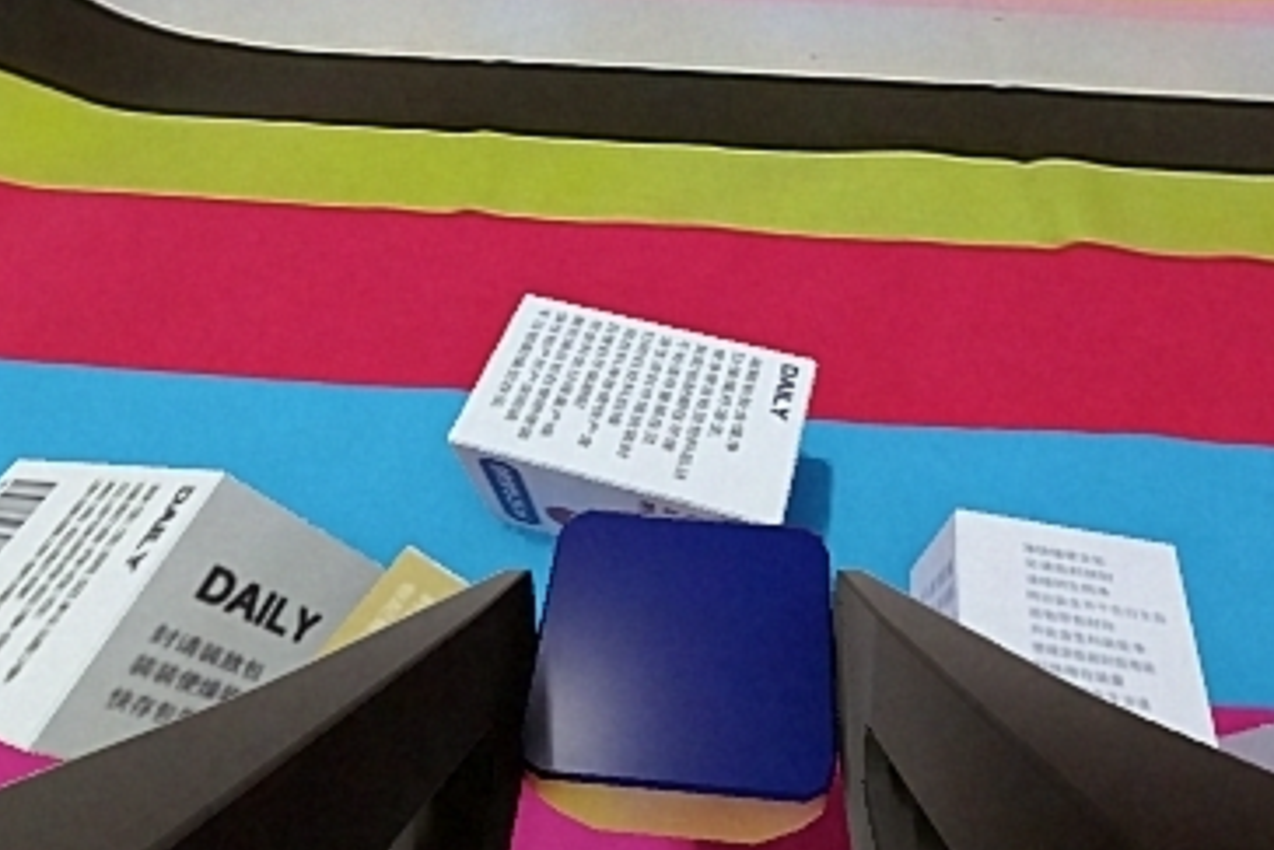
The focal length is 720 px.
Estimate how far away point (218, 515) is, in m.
0.113
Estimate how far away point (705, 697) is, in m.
0.062
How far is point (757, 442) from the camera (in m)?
0.144
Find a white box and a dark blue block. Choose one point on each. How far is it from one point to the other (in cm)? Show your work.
White box: at (551, 449), depth ≈ 14.2 cm
Dark blue block: at (722, 666), depth ≈ 6.4 cm
Difference in the image plane ≈ 3.2 cm
Depth difference = 14.2 - 6.4 = 7.8 cm
Straight-line distance = sqrt(difference in the image plane^2 + depth difference^2) = sqrt(3.2^2 + 7.8^2) = 8.4 cm
